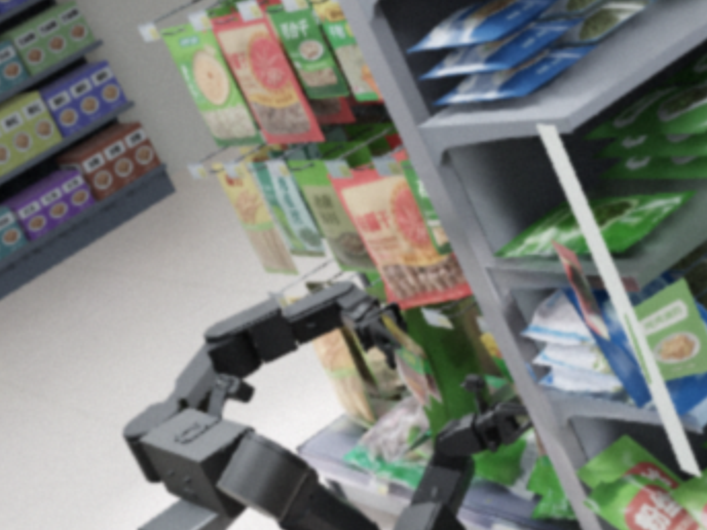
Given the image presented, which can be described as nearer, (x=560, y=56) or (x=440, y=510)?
(x=560, y=56)

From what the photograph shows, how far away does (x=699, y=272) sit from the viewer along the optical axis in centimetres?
263.1

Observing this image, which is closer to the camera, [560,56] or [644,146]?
[560,56]

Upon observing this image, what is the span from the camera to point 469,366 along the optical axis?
11.236 feet

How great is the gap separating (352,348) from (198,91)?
71.3 centimetres

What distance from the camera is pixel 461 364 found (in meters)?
3.388

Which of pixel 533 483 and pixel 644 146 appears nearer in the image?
pixel 644 146

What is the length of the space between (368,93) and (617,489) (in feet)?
2.858

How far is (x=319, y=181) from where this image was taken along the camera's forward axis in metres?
3.362

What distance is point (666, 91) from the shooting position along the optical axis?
2.677 m

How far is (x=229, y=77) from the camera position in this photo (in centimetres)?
344.7

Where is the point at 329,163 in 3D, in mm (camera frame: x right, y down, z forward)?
(-46, -198, 3107)

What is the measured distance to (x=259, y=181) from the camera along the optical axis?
3.601 m

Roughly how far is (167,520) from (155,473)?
0.159 meters

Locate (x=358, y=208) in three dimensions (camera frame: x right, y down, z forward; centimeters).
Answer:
(1.0, -11.3, 319.6)

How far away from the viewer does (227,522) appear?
271.2 centimetres

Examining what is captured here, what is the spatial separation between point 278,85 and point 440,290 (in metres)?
0.533
